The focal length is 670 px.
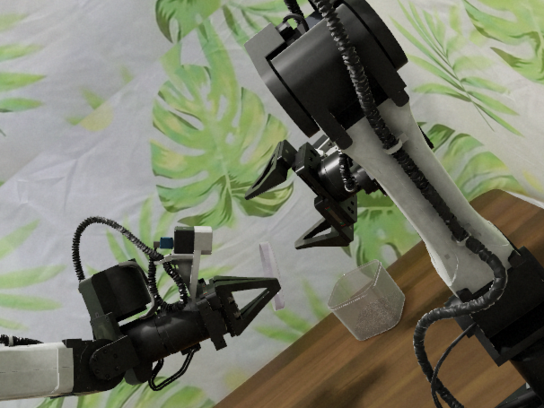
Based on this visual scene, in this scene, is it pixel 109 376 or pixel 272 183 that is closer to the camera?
pixel 109 376

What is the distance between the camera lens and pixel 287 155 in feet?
2.682

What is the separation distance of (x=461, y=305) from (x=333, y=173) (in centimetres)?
29.4

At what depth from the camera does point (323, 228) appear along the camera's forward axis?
0.884 m

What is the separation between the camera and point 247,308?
33.53 inches

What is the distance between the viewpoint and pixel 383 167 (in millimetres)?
505

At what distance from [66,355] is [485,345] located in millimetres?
435

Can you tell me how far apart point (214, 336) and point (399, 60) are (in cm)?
44.2

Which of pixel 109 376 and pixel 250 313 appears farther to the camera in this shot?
pixel 250 313

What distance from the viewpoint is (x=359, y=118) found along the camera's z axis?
484mm

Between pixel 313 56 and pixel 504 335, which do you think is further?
pixel 504 335

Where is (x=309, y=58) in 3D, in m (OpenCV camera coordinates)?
(0.026, -0.101, 0.462)

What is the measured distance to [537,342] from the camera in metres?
0.576

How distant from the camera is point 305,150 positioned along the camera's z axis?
0.816 m

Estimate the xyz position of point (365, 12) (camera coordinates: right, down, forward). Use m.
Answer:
(0.064, -0.131, 0.454)

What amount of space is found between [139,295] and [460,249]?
0.420 meters

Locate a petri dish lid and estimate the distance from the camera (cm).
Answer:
[270,268], 84.8 cm

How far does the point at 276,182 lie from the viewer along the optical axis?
0.801 metres
